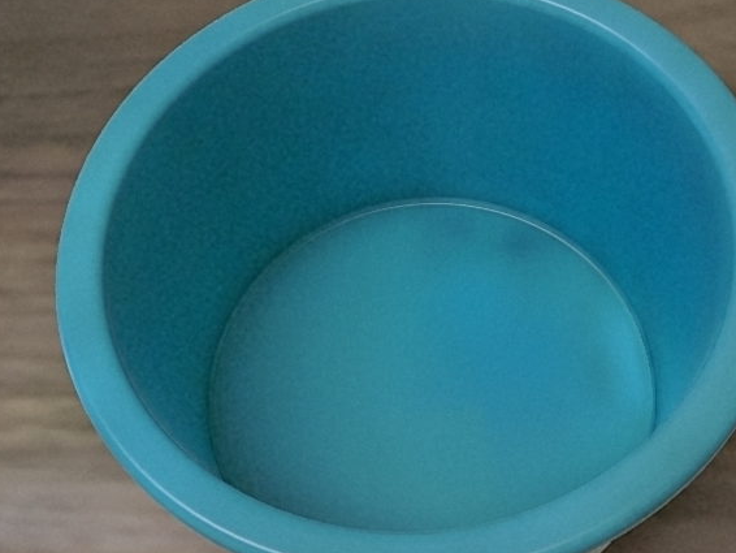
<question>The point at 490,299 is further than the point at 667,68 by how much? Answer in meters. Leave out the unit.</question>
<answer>0.033</answer>
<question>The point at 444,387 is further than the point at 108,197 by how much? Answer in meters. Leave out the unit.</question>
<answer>0.028</answer>
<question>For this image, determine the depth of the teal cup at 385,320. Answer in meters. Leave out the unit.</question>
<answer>0.156</answer>
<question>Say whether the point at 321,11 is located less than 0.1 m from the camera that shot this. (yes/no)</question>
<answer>no</answer>
